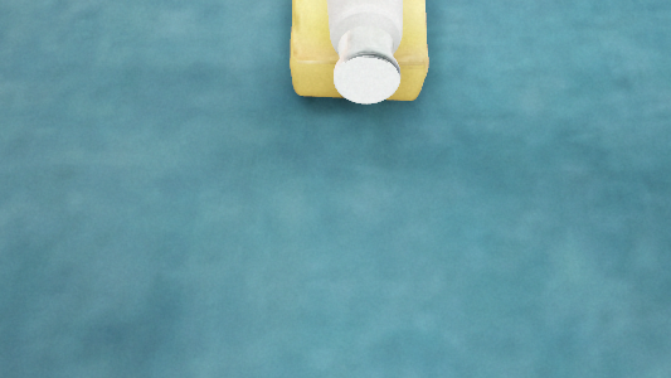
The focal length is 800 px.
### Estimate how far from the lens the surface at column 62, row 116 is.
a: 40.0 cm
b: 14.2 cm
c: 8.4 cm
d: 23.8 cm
a

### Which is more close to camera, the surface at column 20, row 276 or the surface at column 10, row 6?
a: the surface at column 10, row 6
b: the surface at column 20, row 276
b

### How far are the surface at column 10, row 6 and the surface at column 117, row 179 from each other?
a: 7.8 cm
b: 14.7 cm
b

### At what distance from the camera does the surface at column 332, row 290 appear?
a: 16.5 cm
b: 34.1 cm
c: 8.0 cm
b

